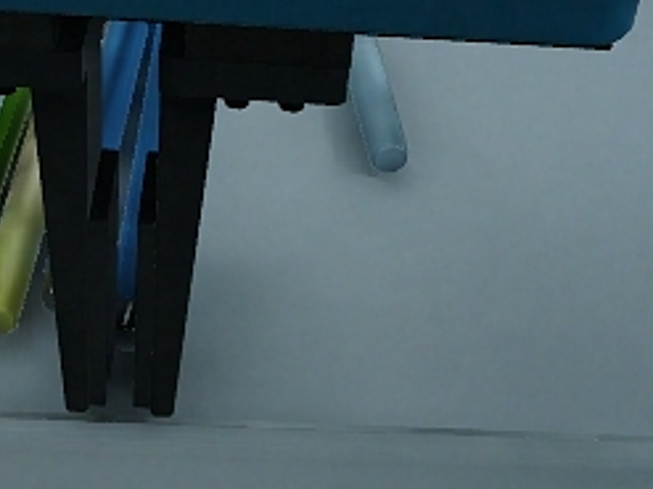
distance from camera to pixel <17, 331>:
26.3cm
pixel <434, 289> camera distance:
28.2cm
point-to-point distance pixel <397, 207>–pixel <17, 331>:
8.5cm
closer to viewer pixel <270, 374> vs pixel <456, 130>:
Pixel <270, 374>
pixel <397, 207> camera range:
29.7cm
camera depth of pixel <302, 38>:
19.4cm
